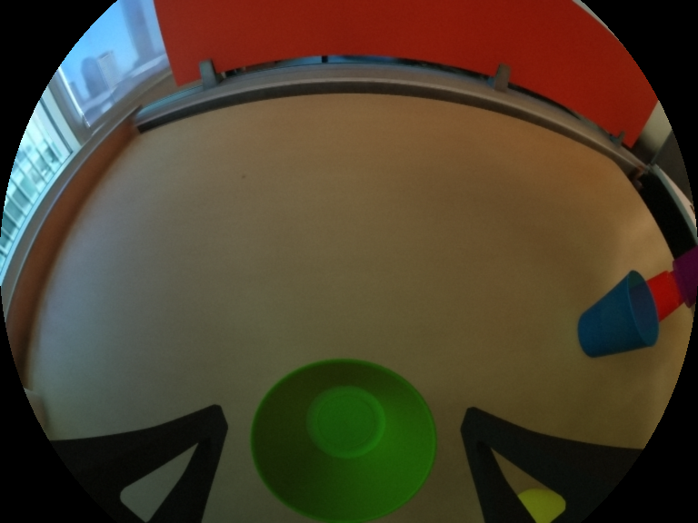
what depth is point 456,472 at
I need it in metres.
0.120 m.
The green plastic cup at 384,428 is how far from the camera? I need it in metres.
0.138 m.
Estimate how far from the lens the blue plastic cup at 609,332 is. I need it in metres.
0.119 m.
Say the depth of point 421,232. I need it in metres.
0.228 m.
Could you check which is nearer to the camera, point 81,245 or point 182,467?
Point 182,467.
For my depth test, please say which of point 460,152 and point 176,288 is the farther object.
Point 460,152.
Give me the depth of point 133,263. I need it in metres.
0.211 m.
